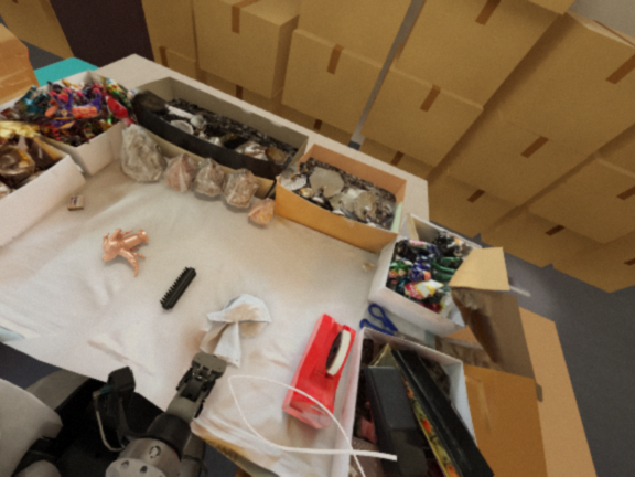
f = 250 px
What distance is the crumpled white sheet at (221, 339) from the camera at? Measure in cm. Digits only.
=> 52
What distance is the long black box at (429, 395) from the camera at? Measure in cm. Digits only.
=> 49
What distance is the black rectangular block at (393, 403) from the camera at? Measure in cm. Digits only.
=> 46
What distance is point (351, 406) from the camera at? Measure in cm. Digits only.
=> 47
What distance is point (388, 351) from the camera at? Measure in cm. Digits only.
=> 54
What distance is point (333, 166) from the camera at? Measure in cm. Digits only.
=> 85
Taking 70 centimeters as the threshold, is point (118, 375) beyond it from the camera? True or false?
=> false
